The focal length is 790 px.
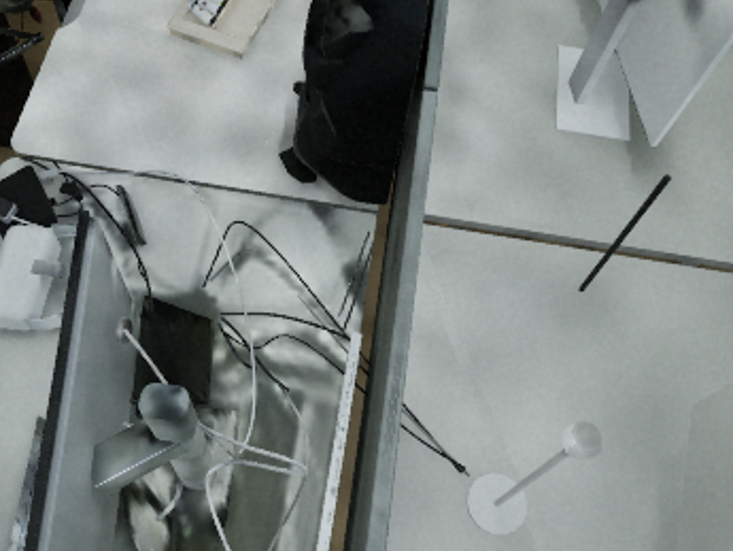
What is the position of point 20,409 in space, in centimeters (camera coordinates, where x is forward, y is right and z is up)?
(132.3, -59.3, -22.9)

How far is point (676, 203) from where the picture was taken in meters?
1.646

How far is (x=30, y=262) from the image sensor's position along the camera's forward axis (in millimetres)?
1359

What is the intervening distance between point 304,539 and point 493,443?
14.28 inches

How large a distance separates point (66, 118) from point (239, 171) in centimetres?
38.0

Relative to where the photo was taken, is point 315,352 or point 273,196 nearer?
point 315,352

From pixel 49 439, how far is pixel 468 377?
30.76 inches

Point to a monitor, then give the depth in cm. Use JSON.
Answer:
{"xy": [179, 524], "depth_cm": 126.1}

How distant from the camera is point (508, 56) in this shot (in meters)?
1.783

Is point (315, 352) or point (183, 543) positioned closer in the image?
point (183, 543)

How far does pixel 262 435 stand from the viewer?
4.417 feet

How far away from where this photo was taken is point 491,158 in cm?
165.3

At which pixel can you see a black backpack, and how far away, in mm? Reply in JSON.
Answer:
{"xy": [355, 45], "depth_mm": 1248}

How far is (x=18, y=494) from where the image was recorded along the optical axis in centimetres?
126.2

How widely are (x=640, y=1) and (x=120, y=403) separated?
115.4 cm

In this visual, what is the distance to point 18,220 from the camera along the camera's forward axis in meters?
1.424

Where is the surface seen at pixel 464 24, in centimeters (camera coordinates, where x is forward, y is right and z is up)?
(181.4, 22.2, 57.4)

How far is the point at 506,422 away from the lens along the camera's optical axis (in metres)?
1.401
